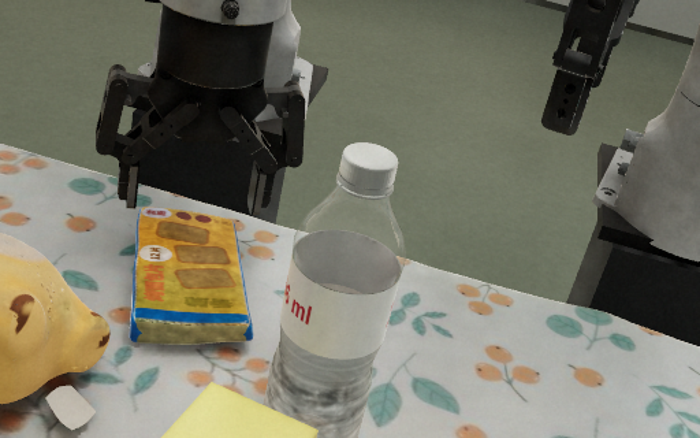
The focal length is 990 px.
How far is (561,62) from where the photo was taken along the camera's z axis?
0.550 metres

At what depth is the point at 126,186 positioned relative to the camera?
2.352 feet

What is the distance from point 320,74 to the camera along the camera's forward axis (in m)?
1.152

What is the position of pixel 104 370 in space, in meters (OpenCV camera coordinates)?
(-0.167, 0.103, 0.674)

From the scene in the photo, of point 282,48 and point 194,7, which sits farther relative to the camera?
point 282,48

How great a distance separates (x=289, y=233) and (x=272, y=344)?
0.510 feet

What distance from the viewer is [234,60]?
651 mm

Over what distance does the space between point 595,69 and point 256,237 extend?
38.8cm

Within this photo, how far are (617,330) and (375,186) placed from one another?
38.1 centimetres

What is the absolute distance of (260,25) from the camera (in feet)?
2.129

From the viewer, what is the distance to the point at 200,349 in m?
0.714

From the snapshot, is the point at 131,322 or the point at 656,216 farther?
the point at 656,216

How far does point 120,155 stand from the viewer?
0.702 meters

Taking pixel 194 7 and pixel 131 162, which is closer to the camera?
pixel 194 7

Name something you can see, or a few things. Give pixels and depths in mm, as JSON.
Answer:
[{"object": "clear water bottle", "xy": [331, 262], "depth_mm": 545}]

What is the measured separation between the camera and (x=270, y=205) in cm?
113.2

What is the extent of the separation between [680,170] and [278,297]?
416 mm

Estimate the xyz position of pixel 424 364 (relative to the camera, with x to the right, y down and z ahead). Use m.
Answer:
(0.056, 0.110, 0.750)
